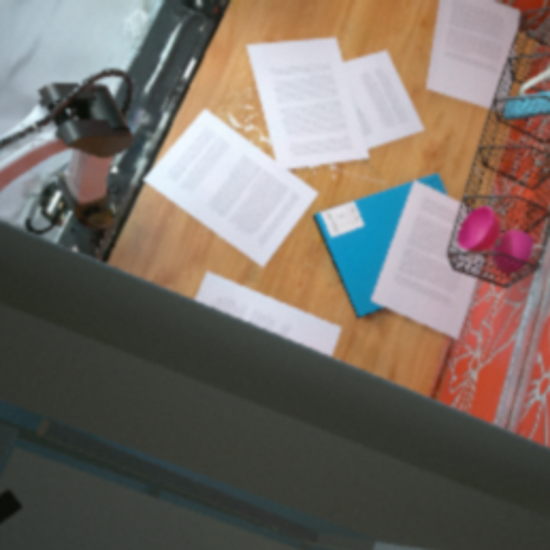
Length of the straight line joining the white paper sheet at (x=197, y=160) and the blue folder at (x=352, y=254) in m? Somewhere around 0.38 metres.
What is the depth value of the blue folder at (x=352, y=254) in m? Roughly 1.63 metres from the viewpoint.
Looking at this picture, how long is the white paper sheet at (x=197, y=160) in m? Around 0.29 metres long.
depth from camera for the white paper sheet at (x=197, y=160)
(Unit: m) It's roughly 1.60 metres from the lens.
